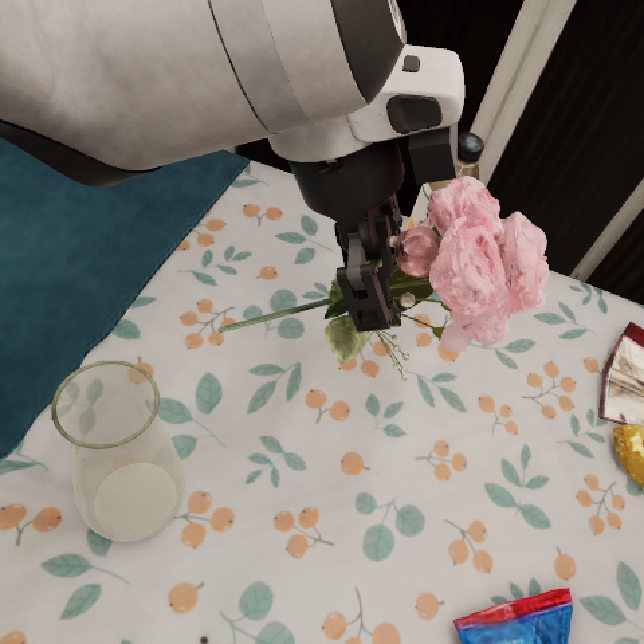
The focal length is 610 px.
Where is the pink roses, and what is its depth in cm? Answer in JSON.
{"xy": [511, 273], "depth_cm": 43.1}
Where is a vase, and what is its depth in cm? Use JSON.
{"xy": [117, 434], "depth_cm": 53.8}
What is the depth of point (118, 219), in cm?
74.2
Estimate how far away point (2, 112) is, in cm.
20.9
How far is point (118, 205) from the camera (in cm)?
75.3
